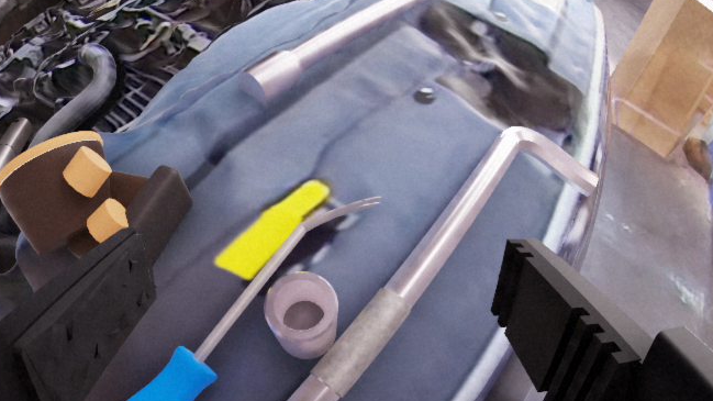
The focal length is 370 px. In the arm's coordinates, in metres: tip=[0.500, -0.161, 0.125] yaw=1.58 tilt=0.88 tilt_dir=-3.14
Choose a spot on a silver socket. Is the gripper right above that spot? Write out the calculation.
Silver socket: pixel (287, 314)
Spot straight below the gripper: (327, 352)
Error right in the picture ~ -0.016 m
Error up in the picture ~ 0.013 m
Picture right, in the arm's axes = (cos(yaw), sin(yaw)) = (cos(1.58), sin(1.58)) = (-0.009, 1.000)
Picture up, in the arm's axes = (-sin(yaw), cos(yaw)) = (-1.000, -0.009)
Move = error right * picture right + error up * picture up = -0.016 * (-0.009, 1.000) + 0.013 * (-1.000, -0.009) = (-0.013, -0.016) m
Goal = tip + move = (0.500, -0.161) + (-0.013, -0.016) = (0.487, -0.177) m
Distance to move = sqrt((-0.013)**2 + (-0.016)**2) = 0.021 m
Lined up (within 0.02 m)? 0.021 >= 0.02, so no
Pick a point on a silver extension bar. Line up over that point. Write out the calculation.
Silver extension bar: pixel (311, 51)
Spot straight below the gripper: (327, 352)
Error right in the picture ~ -0.014 m
Error up in the picture ~ 0.158 m
Picture right, in the arm's axes = (cos(yaw), sin(yaw)) = (cos(1.58), sin(1.58)) = (-0.009, 1.000)
Picture up, in the arm's axes = (-sin(yaw), cos(yaw)) = (-1.000, -0.009)
Move = error right * picture right + error up * picture up = -0.014 * (-0.009, 1.000) + 0.158 * (-1.000, -0.009) = (-0.158, -0.015) m
Goal = tip + move = (0.500, -0.161) + (-0.158, -0.015) = (0.342, -0.176) m
Distance to move = sqrt((-0.158)**2 + (-0.015)**2) = 0.159 m
Lined up before the move (within 0.02 m)? 0.159 >= 0.02, so no
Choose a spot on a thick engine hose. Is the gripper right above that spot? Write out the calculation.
Thick engine hose: pixel (69, 123)
Spot straight below the gripper: (327, 352)
Error right in the picture ~ -0.263 m
Error up in the picture ~ 0.205 m
Picture right, in the arm's axes = (cos(yaw), sin(yaw)) = (cos(1.58), sin(1.58)) = (-0.009, 1.000)
Picture up, in the arm's axes = (-sin(yaw), cos(yaw)) = (-1.000, -0.009)
Move = error right * picture right + error up * picture up = -0.263 * (-0.009, 1.000) + 0.205 * (-1.000, -0.009) = (-0.203, -0.265) m
Goal = tip + move = (0.500, -0.161) + (-0.203, -0.265) = (0.297, -0.426) m
Distance to move = sqrt((-0.203)**2 + (-0.265)**2) = 0.334 m
Lined up (within 0.02 m)? 0.334 >= 0.02, so no
